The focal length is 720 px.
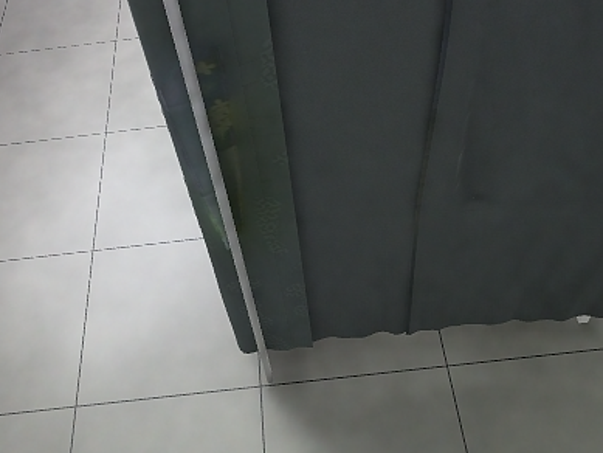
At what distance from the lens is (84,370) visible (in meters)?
2.402

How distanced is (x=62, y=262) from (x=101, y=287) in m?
0.201

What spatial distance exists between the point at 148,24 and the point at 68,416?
60.60 inches

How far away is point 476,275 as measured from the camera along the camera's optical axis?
2.016 m

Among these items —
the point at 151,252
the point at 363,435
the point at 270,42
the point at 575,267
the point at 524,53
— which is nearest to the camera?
the point at 270,42

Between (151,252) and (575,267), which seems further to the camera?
(151,252)

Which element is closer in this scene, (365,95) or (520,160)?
(365,95)

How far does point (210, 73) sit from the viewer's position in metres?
1.300

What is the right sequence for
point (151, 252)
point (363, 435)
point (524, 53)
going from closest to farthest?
point (524, 53) → point (363, 435) → point (151, 252)

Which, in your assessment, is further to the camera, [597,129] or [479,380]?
[479,380]

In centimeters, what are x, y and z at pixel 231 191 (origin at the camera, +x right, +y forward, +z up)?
(-15.6, 159.1, 7.8)

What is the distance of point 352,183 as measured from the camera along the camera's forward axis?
63.98 inches

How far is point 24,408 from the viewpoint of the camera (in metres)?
2.339

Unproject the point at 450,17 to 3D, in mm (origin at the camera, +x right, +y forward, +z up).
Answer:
(267, 1269, 374)

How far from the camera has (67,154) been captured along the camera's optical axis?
2965mm

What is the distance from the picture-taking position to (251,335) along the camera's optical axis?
2.177 m

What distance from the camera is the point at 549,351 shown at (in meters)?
2.326

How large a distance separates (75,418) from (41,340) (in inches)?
12.79

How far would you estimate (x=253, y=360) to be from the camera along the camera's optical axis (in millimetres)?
2379

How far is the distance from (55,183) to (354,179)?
66.59 inches

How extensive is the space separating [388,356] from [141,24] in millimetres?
1484

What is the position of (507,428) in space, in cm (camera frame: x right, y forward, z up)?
(61.8, 219.6, -60.4)

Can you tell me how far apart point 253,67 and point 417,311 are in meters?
1.097
